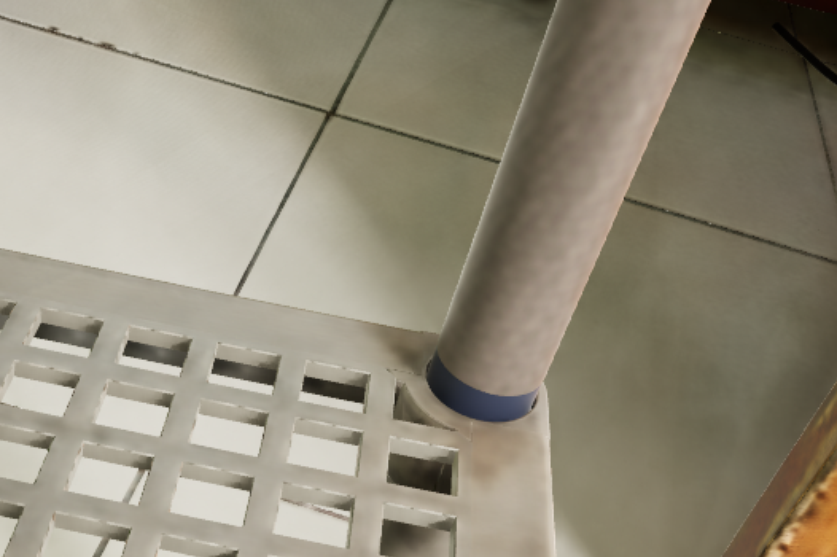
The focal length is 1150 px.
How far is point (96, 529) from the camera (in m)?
0.212
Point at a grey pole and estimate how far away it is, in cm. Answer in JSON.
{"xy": [626, 62], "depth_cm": 19.3}
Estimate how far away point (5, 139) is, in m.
0.773
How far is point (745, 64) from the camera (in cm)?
110.6
